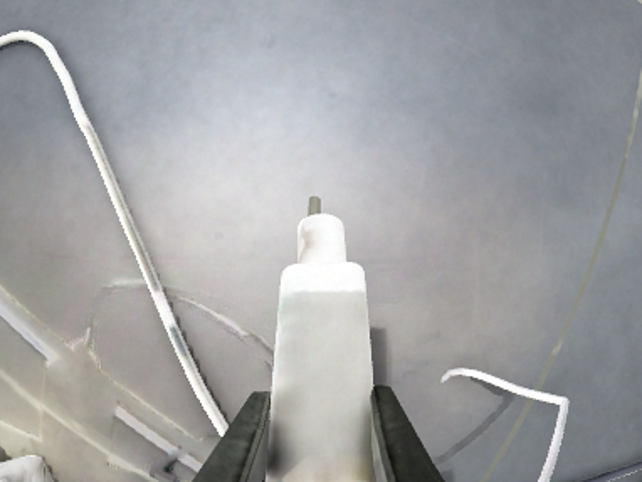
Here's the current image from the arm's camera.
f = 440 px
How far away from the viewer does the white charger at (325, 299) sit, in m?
About 0.105 meters.

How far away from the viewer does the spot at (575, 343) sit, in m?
About 0.208 meters.

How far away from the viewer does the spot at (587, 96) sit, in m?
About 0.216 meters.

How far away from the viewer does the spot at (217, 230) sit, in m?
About 0.203 meters.

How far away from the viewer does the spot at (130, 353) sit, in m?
About 0.198 meters.

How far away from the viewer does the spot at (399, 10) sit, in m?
About 0.213 meters.

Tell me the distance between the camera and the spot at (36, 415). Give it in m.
About 0.193 meters.

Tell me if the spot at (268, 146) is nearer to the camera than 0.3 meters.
Yes.

